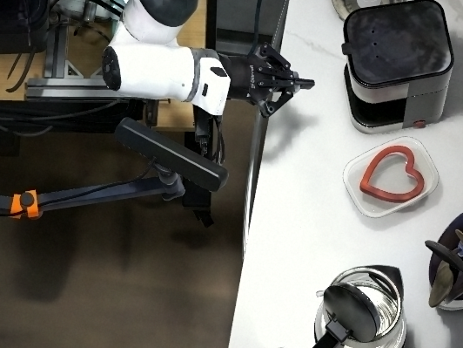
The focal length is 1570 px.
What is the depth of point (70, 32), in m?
3.110
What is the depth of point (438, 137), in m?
2.793
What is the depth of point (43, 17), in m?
2.911
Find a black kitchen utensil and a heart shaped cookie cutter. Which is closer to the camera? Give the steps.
Black kitchen utensil: pixel (444, 251), depth ~ 238.7 cm
Heart shaped cookie cutter: pixel (418, 175), depth ~ 270.8 cm
Comparison: 238.7 < 270.8
Answer: black kitchen utensil
